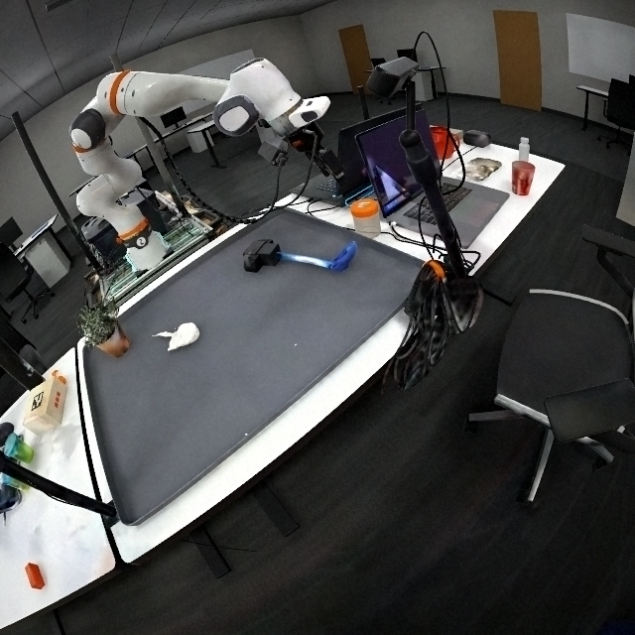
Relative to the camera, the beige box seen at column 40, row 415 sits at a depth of 57.1 centimetres.
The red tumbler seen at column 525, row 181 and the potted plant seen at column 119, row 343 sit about 124.9 centimetres from each other.
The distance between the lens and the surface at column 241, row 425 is 51.0 centimetres.
